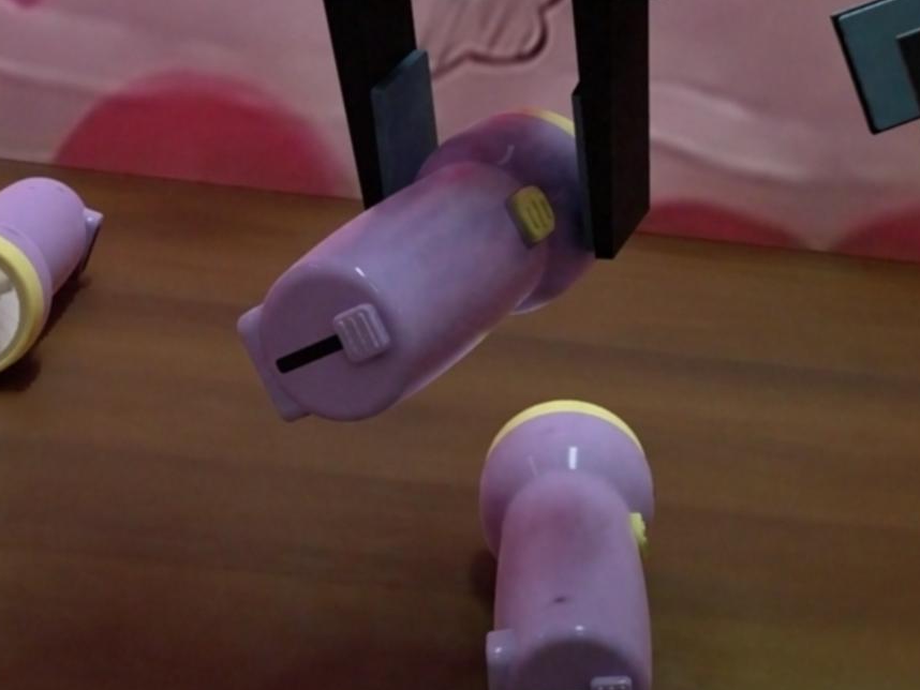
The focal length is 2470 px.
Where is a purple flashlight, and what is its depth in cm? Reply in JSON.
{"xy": [356, 343], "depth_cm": 48.4}
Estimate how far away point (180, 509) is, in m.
0.66
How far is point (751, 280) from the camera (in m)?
0.94
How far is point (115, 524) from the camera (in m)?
0.65
